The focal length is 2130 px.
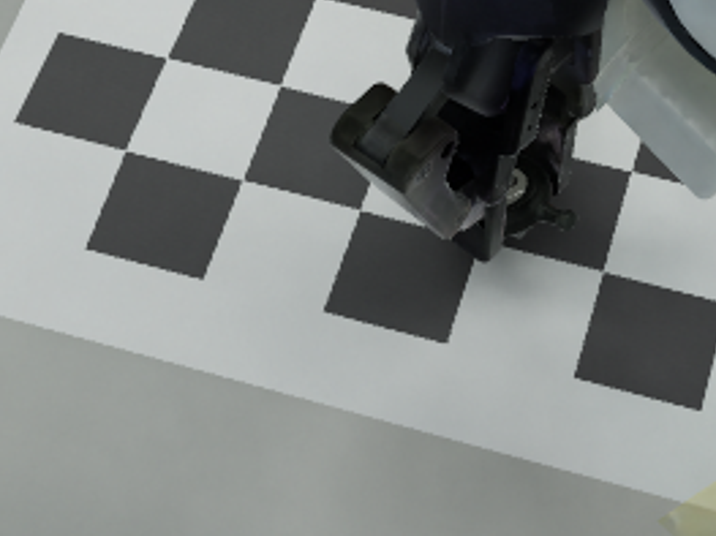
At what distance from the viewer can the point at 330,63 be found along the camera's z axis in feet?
2.381

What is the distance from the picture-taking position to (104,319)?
0.672m

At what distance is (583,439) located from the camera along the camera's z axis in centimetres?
65.1

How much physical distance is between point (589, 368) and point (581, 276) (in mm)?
34

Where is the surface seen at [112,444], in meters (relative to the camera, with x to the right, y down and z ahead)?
(-0.075, 0.054, 0.649)

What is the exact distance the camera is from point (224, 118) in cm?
71.3

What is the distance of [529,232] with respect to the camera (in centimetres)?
69.0

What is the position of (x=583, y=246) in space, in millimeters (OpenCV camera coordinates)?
(73, -7, 687)

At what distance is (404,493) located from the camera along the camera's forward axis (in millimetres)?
641

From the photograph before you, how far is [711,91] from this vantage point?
18.65 inches

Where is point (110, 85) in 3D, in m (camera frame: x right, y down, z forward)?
(-0.084, -0.062, 0.720)

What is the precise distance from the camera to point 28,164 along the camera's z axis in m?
0.703

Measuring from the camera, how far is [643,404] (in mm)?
657
